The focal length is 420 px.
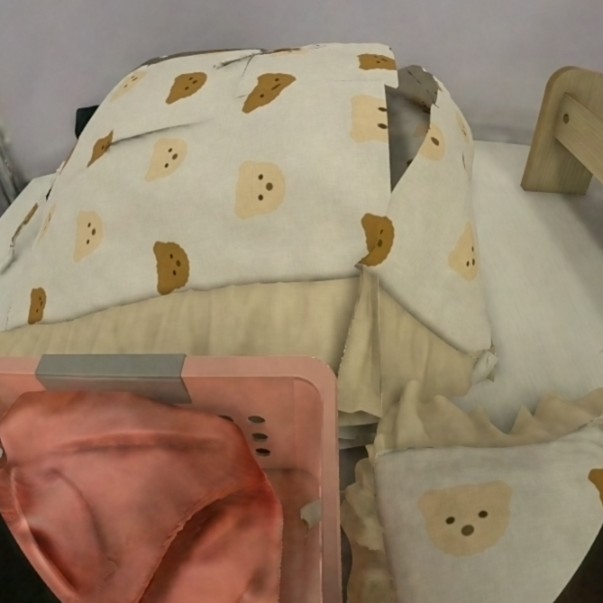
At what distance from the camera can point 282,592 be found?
170mm

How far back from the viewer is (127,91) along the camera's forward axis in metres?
0.313

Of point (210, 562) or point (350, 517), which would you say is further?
point (350, 517)

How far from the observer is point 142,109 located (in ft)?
0.948

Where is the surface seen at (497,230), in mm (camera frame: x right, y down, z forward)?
(179, -69, 357)

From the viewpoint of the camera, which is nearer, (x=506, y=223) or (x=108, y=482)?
(x=108, y=482)

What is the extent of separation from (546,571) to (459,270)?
0.188m

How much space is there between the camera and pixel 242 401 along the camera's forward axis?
0.177 meters

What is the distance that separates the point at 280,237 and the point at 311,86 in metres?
0.106

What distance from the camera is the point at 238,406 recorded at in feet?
0.589

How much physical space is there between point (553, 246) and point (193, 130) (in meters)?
0.322

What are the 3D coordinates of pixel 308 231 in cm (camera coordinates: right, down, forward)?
(0.4, -4.0, 23.9)

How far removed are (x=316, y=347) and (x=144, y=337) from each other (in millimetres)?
107

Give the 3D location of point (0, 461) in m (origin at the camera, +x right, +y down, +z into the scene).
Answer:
(-0.186, 0.089, 0.197)

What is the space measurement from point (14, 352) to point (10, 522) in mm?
188

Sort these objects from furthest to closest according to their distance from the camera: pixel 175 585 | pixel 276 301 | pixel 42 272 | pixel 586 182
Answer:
pixel 586 182, pixel 42 272, pixel 276 301, pixel 175 585

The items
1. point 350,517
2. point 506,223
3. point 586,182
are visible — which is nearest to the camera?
point 350,517

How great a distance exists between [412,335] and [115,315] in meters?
0.188

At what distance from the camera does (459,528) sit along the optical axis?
13.0 centimetres

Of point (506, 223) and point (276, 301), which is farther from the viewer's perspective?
point (506, 223)

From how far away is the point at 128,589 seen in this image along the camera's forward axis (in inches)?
4.29

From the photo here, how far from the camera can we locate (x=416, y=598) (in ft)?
0.405

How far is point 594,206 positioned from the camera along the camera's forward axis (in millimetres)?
386
